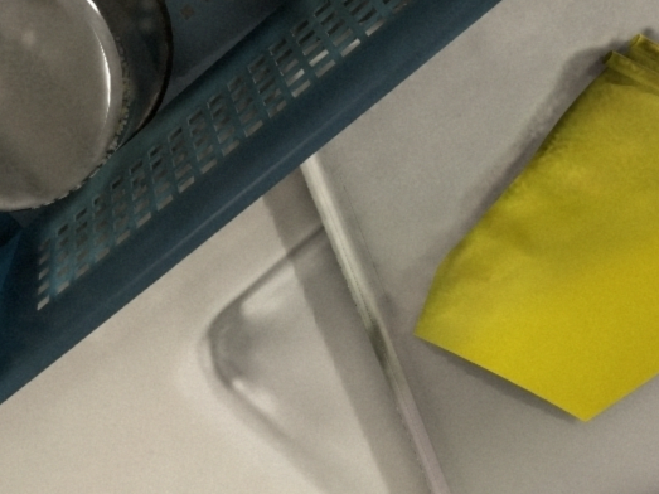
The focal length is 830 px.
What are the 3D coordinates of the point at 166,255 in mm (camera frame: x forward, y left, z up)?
(228, 45, -2)

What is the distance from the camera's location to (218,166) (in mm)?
237

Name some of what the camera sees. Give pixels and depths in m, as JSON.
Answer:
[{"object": "yellow cloth", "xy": [602, 212], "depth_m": 0.307}]

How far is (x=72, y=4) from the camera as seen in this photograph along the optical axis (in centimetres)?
22.5

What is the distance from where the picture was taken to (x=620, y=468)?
35.9 centimetres

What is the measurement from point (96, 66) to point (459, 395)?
0.19 metres

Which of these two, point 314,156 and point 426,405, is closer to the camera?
point 314,156

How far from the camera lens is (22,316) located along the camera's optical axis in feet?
0.84

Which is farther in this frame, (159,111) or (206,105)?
(159,111)

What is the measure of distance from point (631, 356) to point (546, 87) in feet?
0.36

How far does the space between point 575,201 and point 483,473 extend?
123 millimetres

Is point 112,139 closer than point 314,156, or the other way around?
point 112,139

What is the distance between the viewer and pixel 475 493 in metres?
0.36

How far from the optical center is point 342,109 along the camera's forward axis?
0.718 ft

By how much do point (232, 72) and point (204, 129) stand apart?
0.03 metres

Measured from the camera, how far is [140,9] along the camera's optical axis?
0.840 feet

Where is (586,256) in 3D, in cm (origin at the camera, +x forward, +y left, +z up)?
(31.2, -9.3, -0.4)

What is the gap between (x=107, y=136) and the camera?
239 millimetres
